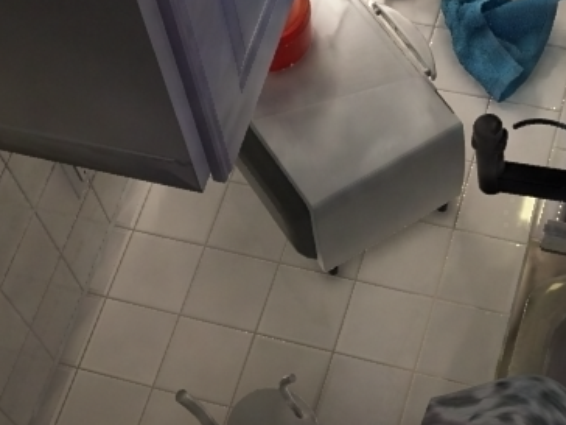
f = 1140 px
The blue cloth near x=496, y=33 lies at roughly one hundred seventy-one centimetres from the camera.
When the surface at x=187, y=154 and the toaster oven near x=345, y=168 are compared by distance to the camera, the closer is the surface at x=187, y=154.
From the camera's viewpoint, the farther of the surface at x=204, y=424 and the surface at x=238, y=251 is the surface at x=238, y=251.
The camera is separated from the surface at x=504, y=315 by one hundred fifty-two centimetres.
